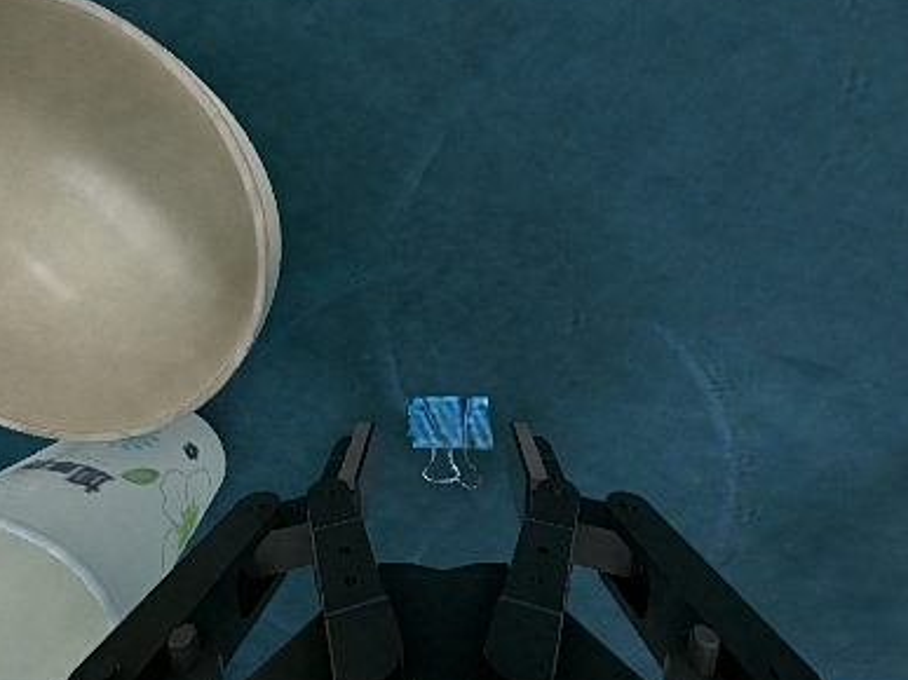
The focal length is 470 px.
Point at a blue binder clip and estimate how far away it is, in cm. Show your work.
Position in the image: (421, 423)
Edge pixels: (411, 443), (492, 443)
Size in pixels = 492 - 411 = 81 px
Physical size ~ 3.2 cm
Distance = focal length * physical size / size in pixels = 470 * 3.2 / 81 = 18.6 cm
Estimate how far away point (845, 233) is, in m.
0.17
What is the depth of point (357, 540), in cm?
11.0
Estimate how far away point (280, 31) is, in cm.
15.7
